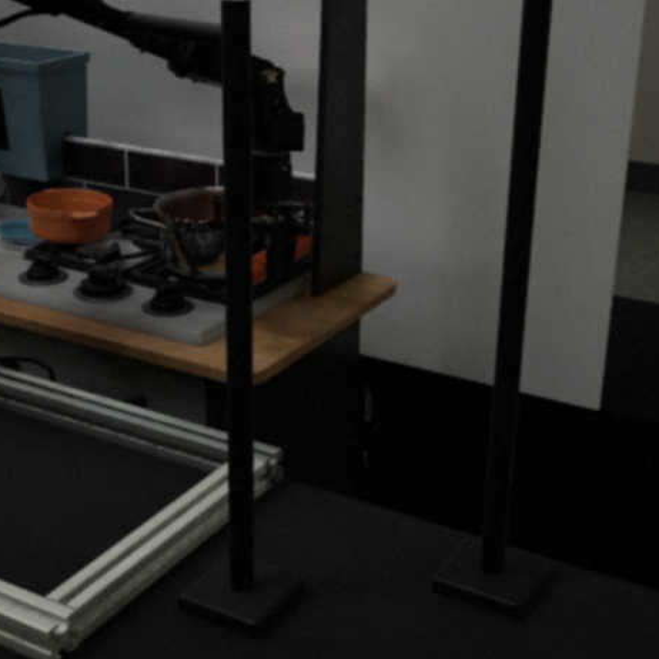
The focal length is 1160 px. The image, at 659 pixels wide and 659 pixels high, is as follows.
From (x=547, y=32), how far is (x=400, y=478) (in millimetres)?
992

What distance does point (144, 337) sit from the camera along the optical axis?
42.41 inches

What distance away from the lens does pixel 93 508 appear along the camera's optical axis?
33.31 inches

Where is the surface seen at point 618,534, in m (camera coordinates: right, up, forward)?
(0.352, -0.249, 1.417)

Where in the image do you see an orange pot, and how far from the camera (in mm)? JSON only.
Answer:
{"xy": [56, 223], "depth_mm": 1208}

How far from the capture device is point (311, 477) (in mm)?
1251

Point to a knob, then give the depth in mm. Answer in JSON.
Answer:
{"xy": [96, 281], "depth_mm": 1138}

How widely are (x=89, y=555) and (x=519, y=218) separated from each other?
37.1 cm

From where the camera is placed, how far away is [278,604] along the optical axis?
2.380 feet

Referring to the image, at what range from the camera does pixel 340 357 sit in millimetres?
1254

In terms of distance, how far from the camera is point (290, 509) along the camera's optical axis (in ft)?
2.79

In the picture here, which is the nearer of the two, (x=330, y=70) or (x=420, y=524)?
(x=420, y=524)

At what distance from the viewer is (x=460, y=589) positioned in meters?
0.74

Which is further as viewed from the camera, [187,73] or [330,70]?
[330,70]

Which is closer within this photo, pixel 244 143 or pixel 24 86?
pixel 244 143

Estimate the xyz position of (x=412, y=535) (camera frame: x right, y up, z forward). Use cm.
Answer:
(5.9, -14.6, 82.0)

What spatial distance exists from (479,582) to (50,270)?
611mm

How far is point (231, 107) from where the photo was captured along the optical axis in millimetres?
617

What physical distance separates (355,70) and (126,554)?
0.59 m
